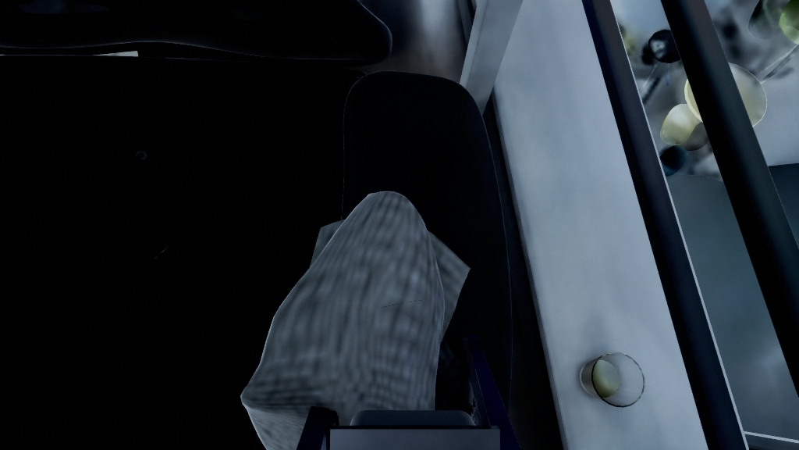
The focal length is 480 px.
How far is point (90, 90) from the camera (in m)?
0.502
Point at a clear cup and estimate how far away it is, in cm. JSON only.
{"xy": [611, 379], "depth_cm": 73.6}
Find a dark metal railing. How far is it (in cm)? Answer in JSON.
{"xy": [707, 63], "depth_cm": 52.7}
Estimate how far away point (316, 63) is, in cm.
53.0
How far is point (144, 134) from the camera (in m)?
0.486
